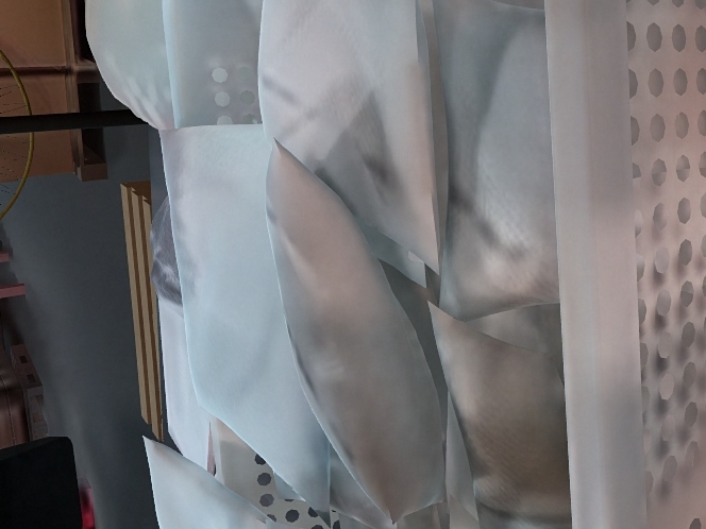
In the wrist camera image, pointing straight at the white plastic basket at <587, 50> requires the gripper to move up.
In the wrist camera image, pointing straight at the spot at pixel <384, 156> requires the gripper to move up.
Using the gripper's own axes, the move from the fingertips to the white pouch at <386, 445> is 0.6 centimetres to the left, 7.5 centimetres down and 13.7 centimetres forward.
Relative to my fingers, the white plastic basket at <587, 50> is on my right.
